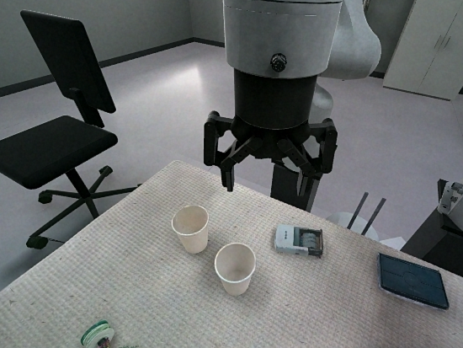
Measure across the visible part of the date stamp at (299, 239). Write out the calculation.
True size ≈ 6.7 cm
Endpoints: (297, 255), (301, 225)
Size in the image = √((301 - 297)² + (255 - 225)²) = 30 px
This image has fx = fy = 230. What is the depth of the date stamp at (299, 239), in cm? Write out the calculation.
Depth = focal length × true size / size in the image = 230 × 6.7 / 30 = 51.4 cm
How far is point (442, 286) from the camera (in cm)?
47.1
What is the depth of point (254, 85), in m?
0.182
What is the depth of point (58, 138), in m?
1.164
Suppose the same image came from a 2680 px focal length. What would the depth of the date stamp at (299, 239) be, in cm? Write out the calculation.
Depth = focal length × true size / size in the image = 2680 × 6.7 / 30 = 598.5 cm
